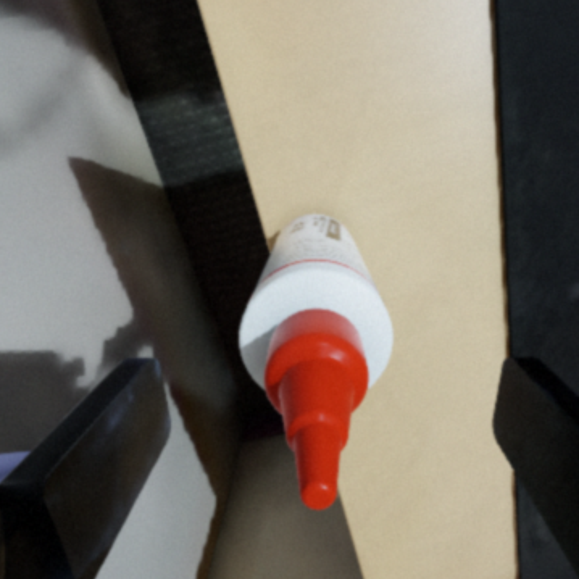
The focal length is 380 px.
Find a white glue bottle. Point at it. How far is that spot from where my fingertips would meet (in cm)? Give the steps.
Where the fingertips would meet: at (330, 368), depth ≈ 9.7 cm
White glue bottle: at (339, 281), depth ≈ 9.4 cm
Forward = object depth − fingertip depth = 9.4 − 9.7 = -0.3 cm
Right of the fingertips ≈ 0.2 cm
Down from the fingertips ≈ -2.2 cm
Distance = √(forward² + right² + down²) = √((-0.3)² + 0.2² + (-2.2)²) = 2.2 cm
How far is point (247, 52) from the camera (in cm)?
16.3
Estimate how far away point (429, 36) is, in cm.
16.3
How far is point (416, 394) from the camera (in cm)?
22.6
